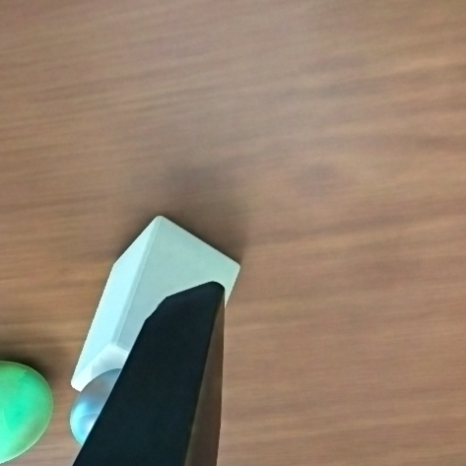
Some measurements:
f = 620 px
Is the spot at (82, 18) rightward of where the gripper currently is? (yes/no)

no

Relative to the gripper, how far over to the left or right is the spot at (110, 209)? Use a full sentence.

For the fingers to line up with the spot at (110, 209), the hand should shift 3in left.

